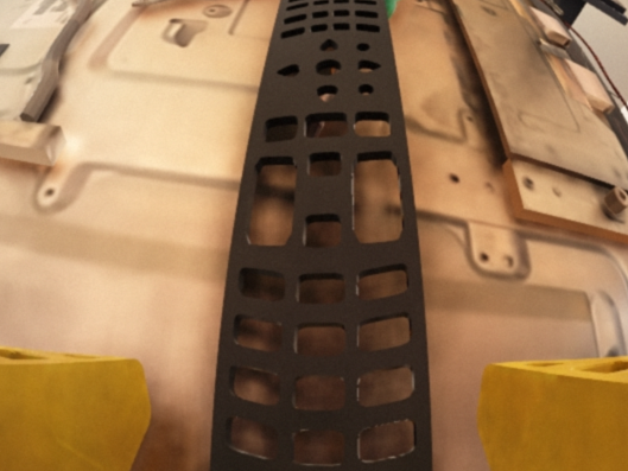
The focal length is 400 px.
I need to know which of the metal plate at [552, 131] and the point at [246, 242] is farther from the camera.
the metal plate at [552, 131]

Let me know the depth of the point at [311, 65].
13.6 cm

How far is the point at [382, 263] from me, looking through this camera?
9.5 cm

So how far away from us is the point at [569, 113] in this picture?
17.6 cm

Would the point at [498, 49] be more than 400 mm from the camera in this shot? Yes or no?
no

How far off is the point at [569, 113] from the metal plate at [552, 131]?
3.1 cm

